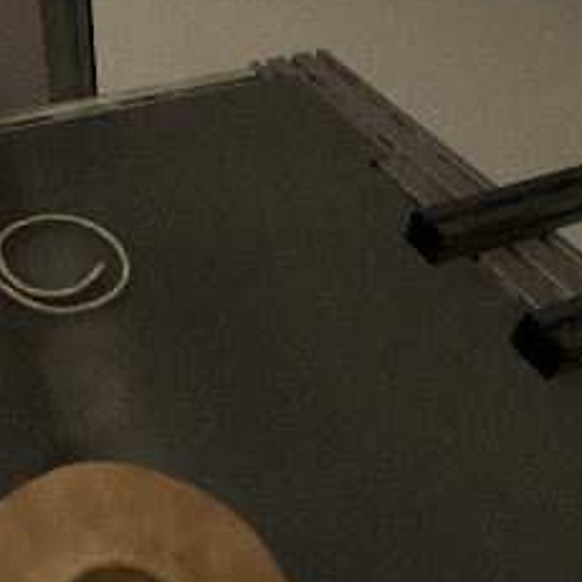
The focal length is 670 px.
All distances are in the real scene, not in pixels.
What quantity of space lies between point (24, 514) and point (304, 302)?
0.835ft

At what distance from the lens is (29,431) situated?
13.65 inches

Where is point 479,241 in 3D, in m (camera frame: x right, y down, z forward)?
(0.127, -0.037, 0.503)

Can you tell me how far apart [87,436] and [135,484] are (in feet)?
0.44

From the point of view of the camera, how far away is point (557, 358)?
16.38 inches

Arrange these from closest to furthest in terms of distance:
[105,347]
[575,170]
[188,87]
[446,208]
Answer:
[105,347] < [446,208] < [575,170] < [188,87]

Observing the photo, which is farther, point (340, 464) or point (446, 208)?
point (446, 208)

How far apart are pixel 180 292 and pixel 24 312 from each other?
101 millimetres

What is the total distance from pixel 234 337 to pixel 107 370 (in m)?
0.08

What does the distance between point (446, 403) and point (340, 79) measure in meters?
0.38

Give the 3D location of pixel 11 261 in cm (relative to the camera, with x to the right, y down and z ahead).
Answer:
(-19.0, -1.8, 42.7)

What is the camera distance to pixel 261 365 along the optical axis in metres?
0.40

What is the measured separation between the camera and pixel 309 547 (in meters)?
0.34

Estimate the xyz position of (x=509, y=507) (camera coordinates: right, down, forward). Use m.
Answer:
(0.101, 0.103, 0.369)

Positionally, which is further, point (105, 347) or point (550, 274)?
point (550, 274)

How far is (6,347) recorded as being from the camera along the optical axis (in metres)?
0.38

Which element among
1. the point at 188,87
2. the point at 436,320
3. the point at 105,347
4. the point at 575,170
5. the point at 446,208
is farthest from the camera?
the point at 188,87

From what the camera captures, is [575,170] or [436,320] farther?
[575,170]

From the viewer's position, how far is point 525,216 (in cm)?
49.9

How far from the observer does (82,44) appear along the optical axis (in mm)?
563

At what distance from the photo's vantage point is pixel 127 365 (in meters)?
0.39

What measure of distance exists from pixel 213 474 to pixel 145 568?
0.14 m

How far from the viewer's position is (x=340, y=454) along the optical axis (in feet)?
1.22
